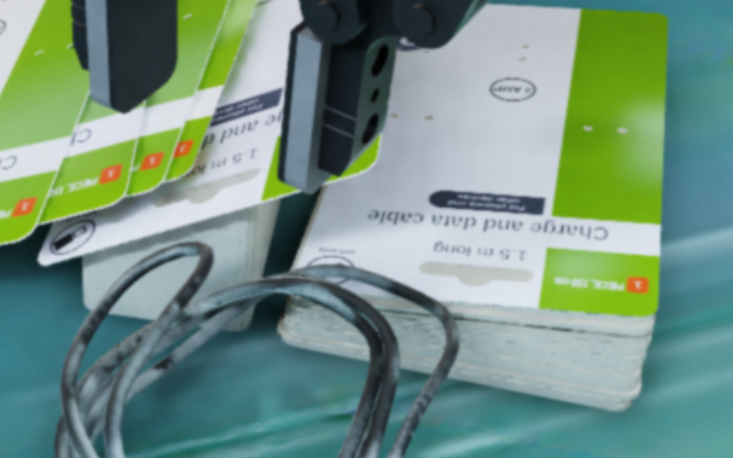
the spot at pixel (439, 438) distance from viewpoint:
380mm
measured depth of the spot at pixel (178, 305):
322mm
the spot at pixel (554, 357) range from camera:
389mm
the spot at pixel (678, 171) z distance from camera:
484mm
farther one between the spot at pixel (615, 113) and the spot at pixel (632, 278):
the spot at pixel (615, 113)
Euclidean distance the spot at pixel (178, 305) to the spot at pixel (554, 357):
116mm
spatial distance the spot at pixel (439, 438) to the spot at pixel (678, 171):
155mm
